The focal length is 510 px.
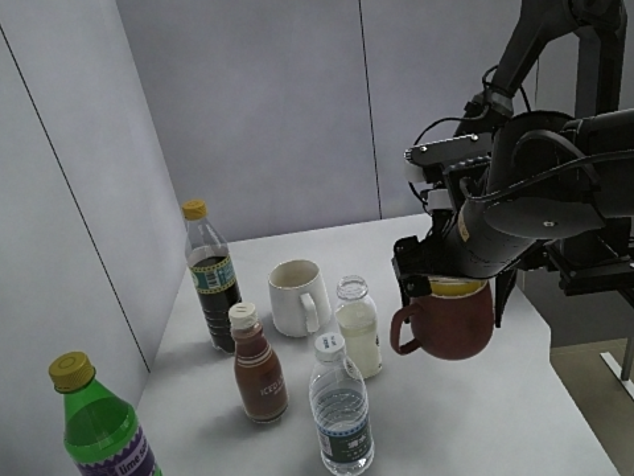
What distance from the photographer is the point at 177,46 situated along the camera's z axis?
0.930m

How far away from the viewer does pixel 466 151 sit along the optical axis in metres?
0.417

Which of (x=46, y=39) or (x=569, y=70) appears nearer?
(x=46, y=39)

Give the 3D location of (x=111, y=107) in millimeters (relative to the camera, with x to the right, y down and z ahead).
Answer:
(-312, -198, 788)

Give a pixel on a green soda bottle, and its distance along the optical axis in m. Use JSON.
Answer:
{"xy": [108, 442], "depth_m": 0.444}

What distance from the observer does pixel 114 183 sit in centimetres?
75.3

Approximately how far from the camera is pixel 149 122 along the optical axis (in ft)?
3.183

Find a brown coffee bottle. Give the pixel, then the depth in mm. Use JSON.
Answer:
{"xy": [250, 343], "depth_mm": 593}

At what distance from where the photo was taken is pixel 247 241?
3.581ft

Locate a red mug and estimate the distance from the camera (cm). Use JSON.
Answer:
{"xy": [468, 331], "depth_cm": 51.4}

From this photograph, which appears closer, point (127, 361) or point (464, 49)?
point (127, 361)

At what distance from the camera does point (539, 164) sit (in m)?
0.271

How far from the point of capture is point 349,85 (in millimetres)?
982

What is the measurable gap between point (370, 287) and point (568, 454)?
40.9 centimetres

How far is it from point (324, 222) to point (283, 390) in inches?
21.03

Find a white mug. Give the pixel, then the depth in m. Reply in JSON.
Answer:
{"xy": [307, 295], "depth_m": 0.749}

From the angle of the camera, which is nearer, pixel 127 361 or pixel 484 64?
pixel 127 361

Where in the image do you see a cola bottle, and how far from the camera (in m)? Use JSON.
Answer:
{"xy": [202, 242], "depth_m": 0.689}

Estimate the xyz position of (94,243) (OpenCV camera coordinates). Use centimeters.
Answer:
(-28.4, 0.8, 66.4)

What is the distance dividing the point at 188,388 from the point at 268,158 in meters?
0.496

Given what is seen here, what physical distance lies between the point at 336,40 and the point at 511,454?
2.443 feet

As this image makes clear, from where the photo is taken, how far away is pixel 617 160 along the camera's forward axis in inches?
9.57

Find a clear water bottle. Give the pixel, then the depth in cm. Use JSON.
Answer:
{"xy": [340, 452], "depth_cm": 53.9}
